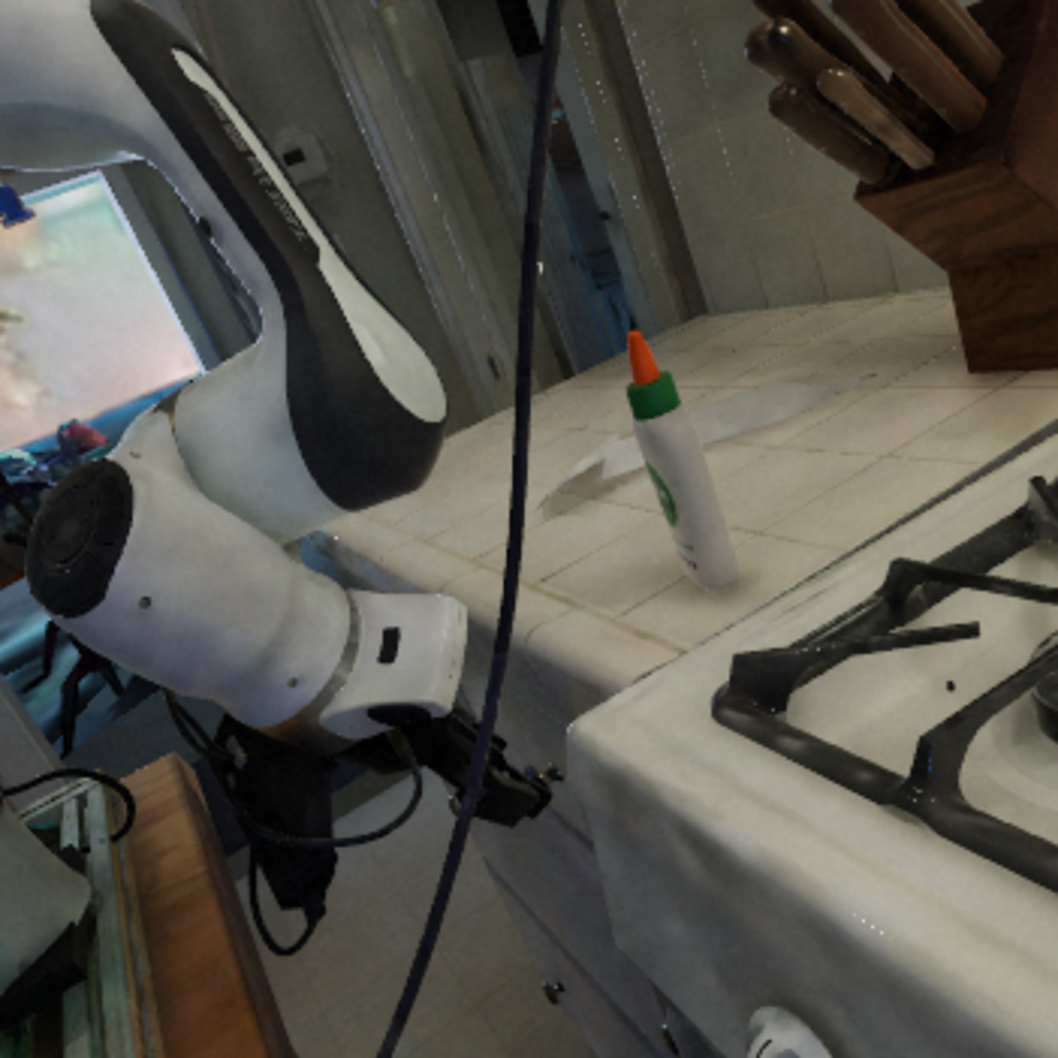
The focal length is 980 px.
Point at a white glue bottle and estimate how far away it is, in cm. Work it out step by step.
Location: (676, 489)
Edge pixels: (660, 416), (718, 590)
Apparent span = √((718 − 660)² + (590 − 416)²) = 183 px
Actual span ≈ 10.1 cm
Depth = focal length × actual span / apparent span = 980 × 10.1 / 183 = 54.1 cm
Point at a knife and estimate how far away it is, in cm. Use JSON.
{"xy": [929, 70], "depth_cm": 54.3}
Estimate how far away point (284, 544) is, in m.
0.53
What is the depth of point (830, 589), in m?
0.51
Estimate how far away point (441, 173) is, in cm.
198.3
